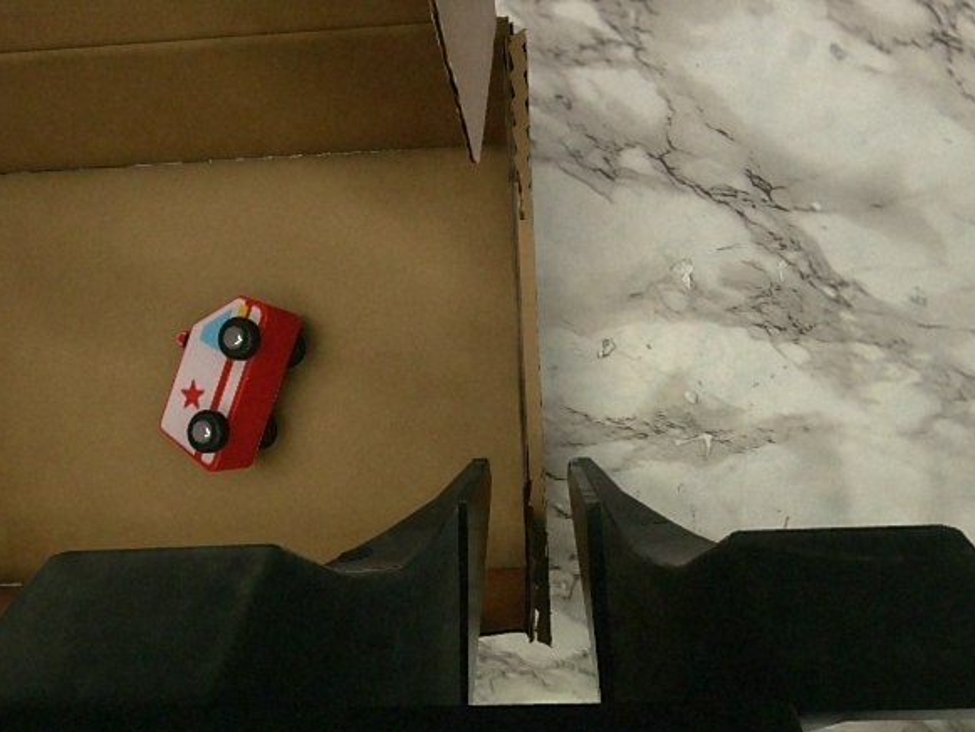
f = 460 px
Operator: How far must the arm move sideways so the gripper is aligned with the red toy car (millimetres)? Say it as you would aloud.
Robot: Left one hundred three millimetres.
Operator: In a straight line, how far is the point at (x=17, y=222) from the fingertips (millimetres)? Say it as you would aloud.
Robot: Two hundred fifty millimetres.
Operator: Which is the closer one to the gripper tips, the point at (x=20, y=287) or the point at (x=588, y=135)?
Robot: The point at (x=588, y=135).
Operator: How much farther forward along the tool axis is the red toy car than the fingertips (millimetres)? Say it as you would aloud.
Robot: Forty-one millimetres.
